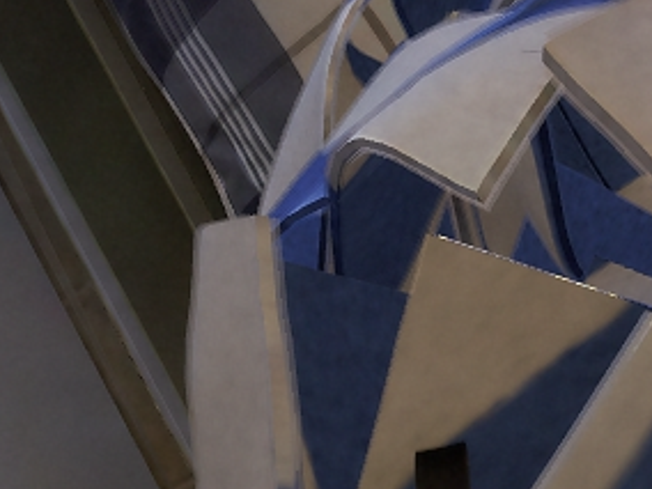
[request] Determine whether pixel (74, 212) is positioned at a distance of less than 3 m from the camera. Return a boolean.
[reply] True
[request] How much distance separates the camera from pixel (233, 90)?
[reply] Around 0.93 m
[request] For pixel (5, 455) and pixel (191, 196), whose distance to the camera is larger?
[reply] Pixel (191, 196)
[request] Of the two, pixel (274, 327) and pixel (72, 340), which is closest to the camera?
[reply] Pixel (274, 327)
